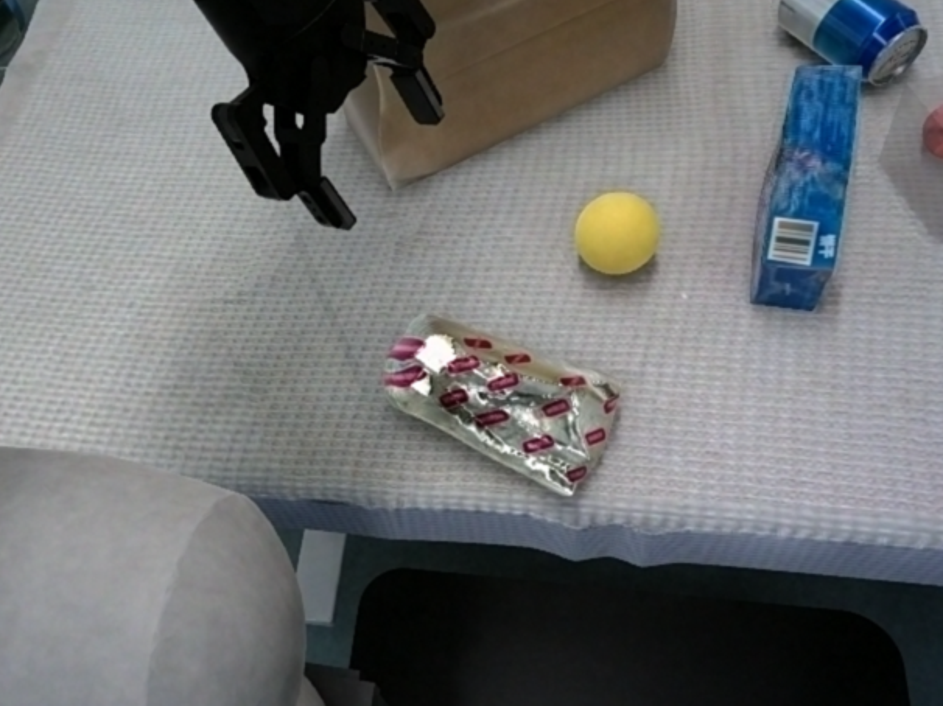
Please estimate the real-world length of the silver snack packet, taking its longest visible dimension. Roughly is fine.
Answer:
6 inches.
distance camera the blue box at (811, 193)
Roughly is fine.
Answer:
About 25 inches.
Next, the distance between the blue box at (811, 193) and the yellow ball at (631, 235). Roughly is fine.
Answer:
I'd say 5 inches.
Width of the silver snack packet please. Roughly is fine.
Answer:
Looks like 3 inches.
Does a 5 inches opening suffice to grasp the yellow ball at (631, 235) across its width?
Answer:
Yes.
